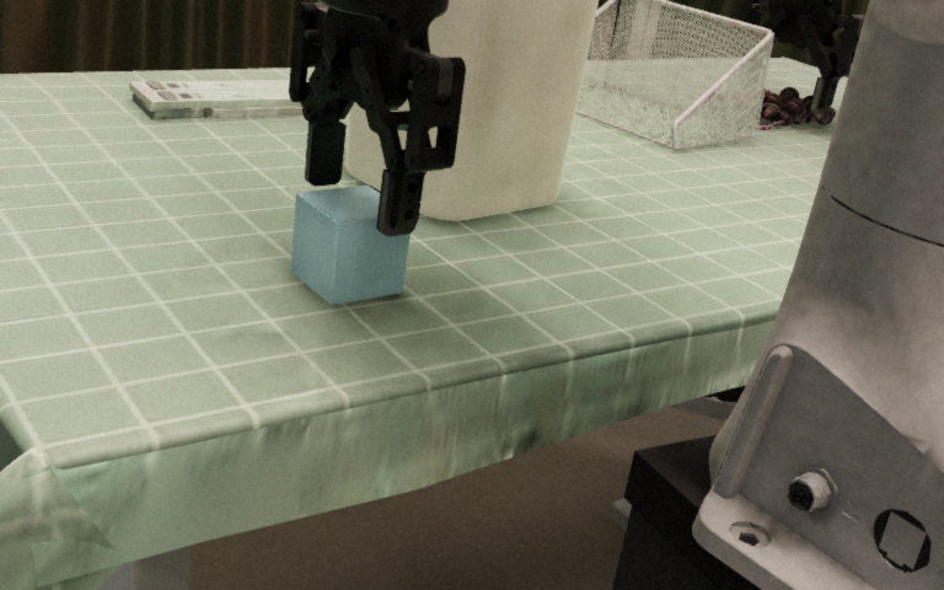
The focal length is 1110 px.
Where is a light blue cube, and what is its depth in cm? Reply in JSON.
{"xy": [338, 251], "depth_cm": 63.3}
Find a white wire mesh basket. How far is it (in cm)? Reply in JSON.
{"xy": [729, 73], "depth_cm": 106.0}
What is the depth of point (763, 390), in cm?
44.1
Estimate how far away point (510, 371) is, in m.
0.612
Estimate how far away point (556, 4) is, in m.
0.766
